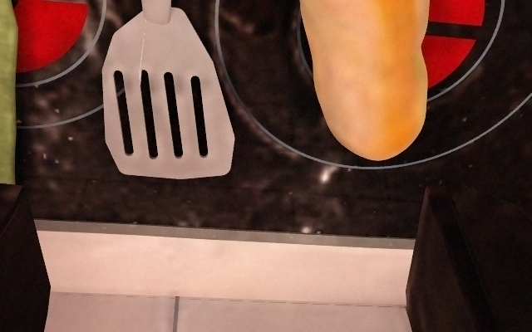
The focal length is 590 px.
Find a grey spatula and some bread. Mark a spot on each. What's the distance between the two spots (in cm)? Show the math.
Grey spatula: at (184, 56), depth: about 16.9 cm
Bread: at (375, 116), depth: about 15.9 cm
Difference in the image plane: about 5.6 cm
Depth difference = 16.9 - 15.9 = 1.0 cm
Total distance = sqrt(difference in the image plane^2 + depth difference^2) = sqrt(5.6^2 + 1.0^2) = 5.7 cm
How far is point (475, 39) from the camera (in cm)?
17.8
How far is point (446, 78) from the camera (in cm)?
18.5
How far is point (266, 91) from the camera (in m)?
0.18
